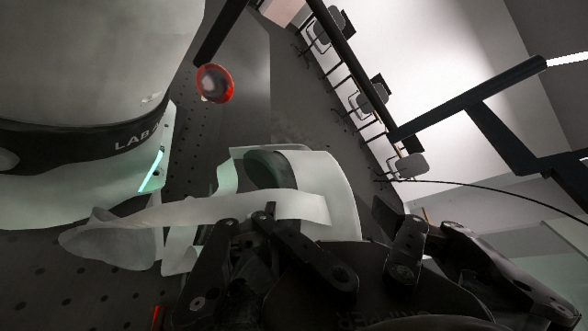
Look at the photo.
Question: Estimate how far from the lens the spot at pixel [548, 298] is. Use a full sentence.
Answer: In this image, the depth of the spot at pixel [548, 298] is roughly 6.4 centimeters.

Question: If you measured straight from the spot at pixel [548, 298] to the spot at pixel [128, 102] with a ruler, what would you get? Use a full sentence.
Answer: The spot at pixel [548, 298] and the spot at pixel [128, 102] are 20.3 centimeters apart.

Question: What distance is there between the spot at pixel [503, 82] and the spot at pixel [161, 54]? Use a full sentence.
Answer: From the spot at pixel [503, 82] to the spot at pixel [161, 54] it is 54.0 centimeters.

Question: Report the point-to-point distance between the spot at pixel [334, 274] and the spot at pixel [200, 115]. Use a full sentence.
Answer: Measured point to point, the spot at pixel [334, 274] and the spot at pixel [200, 115] are 39.0 centimeters apart.

